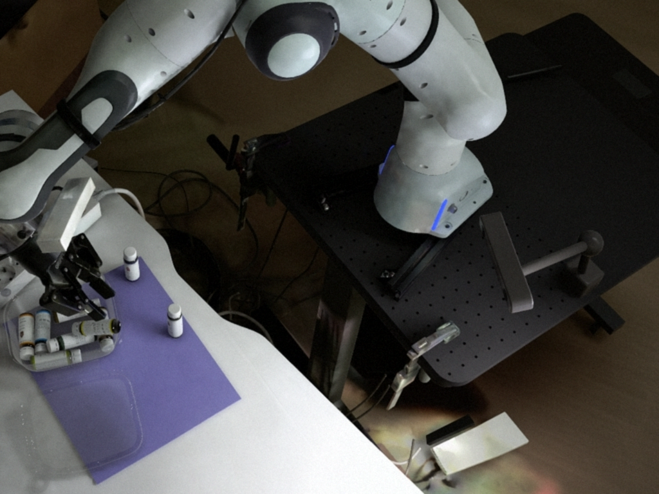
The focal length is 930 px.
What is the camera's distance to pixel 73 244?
1.396 meters

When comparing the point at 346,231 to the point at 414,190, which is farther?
the point at 346,231

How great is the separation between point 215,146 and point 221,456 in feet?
2.403

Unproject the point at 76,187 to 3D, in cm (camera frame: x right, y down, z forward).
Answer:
(-36.0, -8.5, 132.4)

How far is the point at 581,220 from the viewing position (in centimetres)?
175.7

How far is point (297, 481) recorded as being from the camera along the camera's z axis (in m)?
1.431

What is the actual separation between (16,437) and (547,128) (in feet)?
3.813

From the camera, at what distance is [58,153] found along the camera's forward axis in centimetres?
114.6

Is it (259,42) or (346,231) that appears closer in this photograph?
(259,42)

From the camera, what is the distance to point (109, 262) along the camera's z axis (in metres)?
1.623

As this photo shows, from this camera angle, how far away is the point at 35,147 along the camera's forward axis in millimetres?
1137

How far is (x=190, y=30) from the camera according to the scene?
1135 millimetres

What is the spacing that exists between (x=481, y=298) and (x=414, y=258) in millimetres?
136

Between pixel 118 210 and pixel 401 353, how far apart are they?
0.958m

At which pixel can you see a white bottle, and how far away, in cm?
(91, 327), 147.1 cm

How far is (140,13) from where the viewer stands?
3.708ft

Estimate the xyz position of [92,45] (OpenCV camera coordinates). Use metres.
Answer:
(-0.297, -0.251, 1.163)

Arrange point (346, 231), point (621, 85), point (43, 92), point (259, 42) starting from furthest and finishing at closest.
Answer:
point (43, 92)
point (621, 85)
point (346, 231)
point (259, 42)
